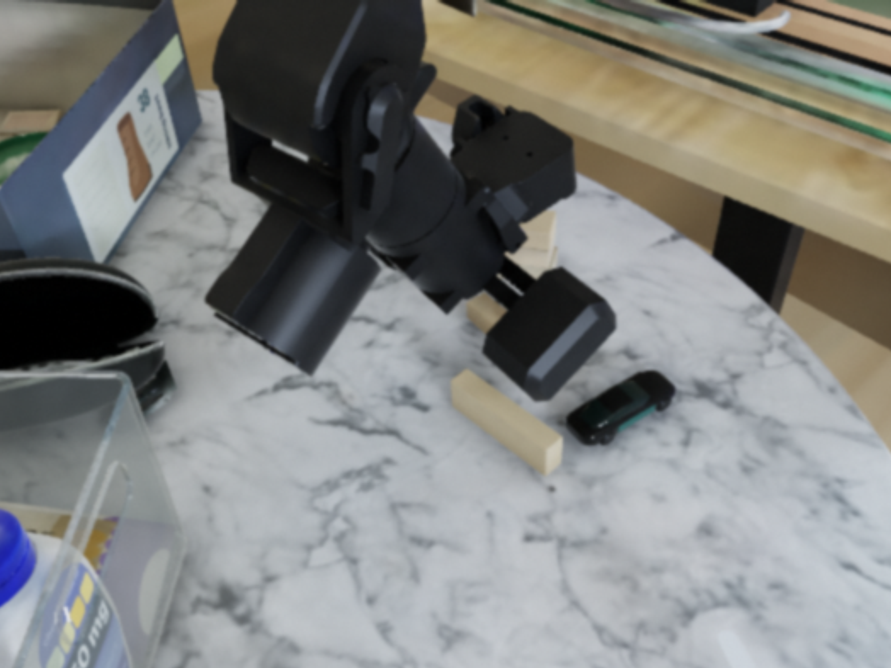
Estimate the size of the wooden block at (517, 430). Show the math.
Real size ~ 7.8 cm
Endpoints: (452, 380), (560, 462)
Size in the image = sqrt((560 - 452)**2 + (462 - 380)**2) = 136 px
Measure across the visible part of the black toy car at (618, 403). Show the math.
Real size ~ 2.5 cm
Endpoints: (609, 387), (631, 424)
Size in the image = sqrt((631 - 609)**2 + (424 - 387)**2) = 43 px
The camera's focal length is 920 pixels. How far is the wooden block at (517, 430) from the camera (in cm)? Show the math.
Distance from the camera = focal length * real size / size in the image = 920 * 7.8 / 136 = 52.8 cm
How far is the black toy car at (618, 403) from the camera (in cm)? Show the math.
Distance from the camera = focal length * real size / size in the image = 920 * 2.5 / 43 = 53.5 cm
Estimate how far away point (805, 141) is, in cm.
62.9
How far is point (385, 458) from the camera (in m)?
0.54
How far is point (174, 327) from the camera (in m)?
0.62
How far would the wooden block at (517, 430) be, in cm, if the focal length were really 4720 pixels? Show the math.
Distance from the camera = focal length * real size / size in the image = 4720 * 7.8 / 136 = 270.7 cm
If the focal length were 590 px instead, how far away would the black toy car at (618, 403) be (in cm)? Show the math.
Distance from the camera = focal length * real size / size in the image = 590 * 2.5 / 43 = 34.3 cm
